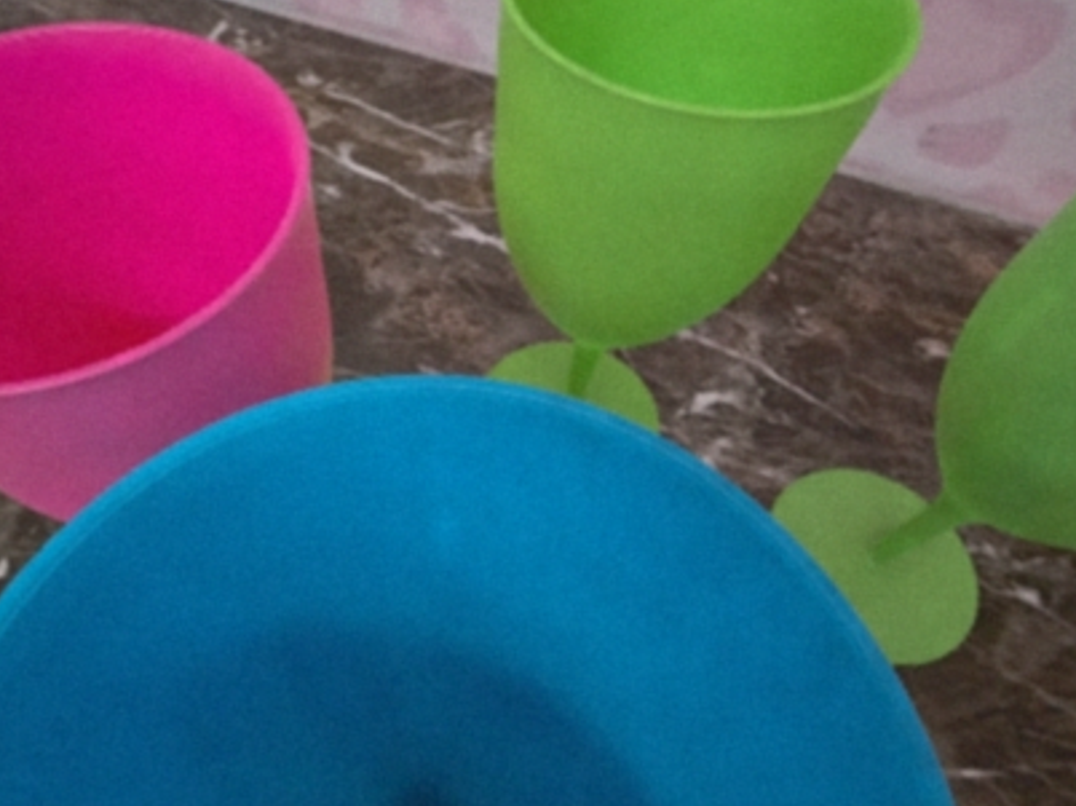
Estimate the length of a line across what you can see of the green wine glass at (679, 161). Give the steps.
Actual span ≈ 7.5 cm
Edges: (498, 37), (789, 236)
Span in the image = √((789 − 498)² + (236 − 37)²) = 353 px
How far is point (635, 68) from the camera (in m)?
0.191
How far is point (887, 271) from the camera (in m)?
0.323
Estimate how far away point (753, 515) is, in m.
0.066
